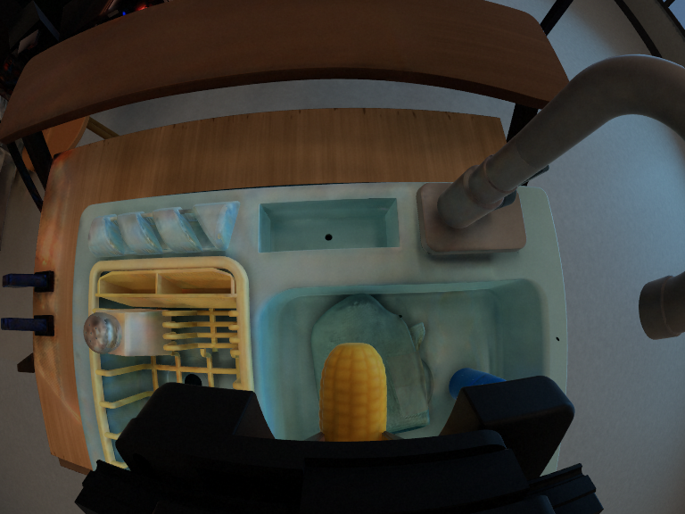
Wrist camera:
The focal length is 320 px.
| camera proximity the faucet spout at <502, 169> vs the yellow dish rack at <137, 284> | faucet spout |
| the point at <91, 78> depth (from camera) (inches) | 8.1 |
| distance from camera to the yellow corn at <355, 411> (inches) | 5.1 |
